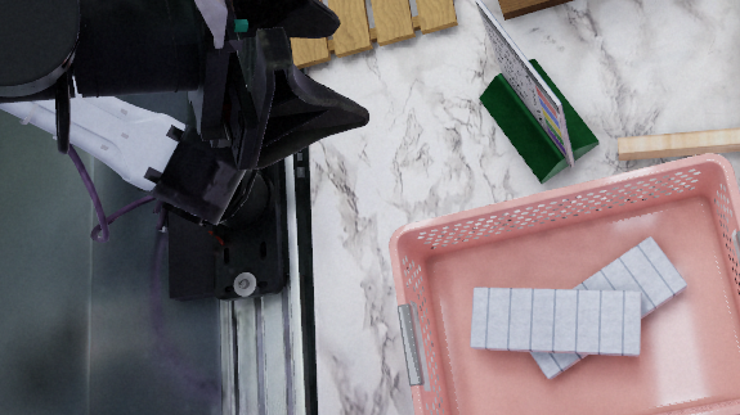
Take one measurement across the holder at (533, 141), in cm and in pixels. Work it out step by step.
Physical size ≈ 11.4 cm
Edges: (489, 83), (556, 174)
Size in the image = √((556 - 489)² + (174 - 83)²) = 113 px
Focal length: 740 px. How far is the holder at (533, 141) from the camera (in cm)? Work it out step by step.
Depth = focal length · physical size / size in the image = 740 · 11.4 / 113 = 74.7 cm
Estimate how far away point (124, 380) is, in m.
0.778
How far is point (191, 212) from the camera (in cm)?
62.5
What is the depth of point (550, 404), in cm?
67.9
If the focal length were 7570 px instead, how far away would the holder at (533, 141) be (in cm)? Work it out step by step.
Depth = focal length · physical size / size in the image = 7570 · 11.4 / 113 = 763.7 cm
